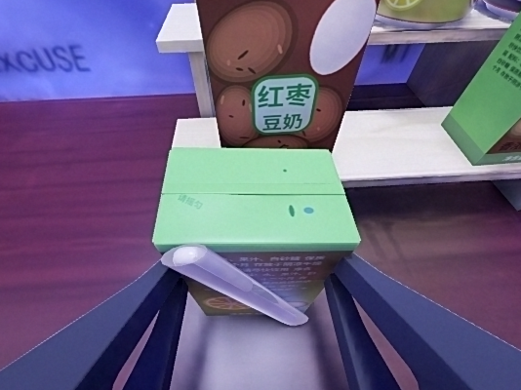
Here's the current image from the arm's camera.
**is the small green juice box @ (253, 207) thinner than 8 cm across**
yes

**Between the green drink carton @ (304, 16) and the small green juice box @ (253, 207), how far is it (cm)? Reply in plain English.**
Looks like 7.0 cm.

